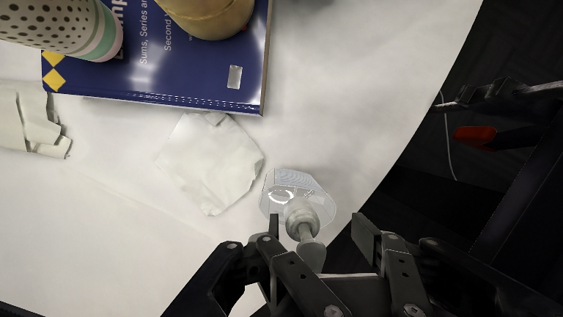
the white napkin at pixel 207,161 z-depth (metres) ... 0.281
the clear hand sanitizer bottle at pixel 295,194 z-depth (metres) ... 0.183
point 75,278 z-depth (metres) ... 0.300
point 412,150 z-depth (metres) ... 1.038
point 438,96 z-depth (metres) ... 1.006
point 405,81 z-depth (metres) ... 0.276
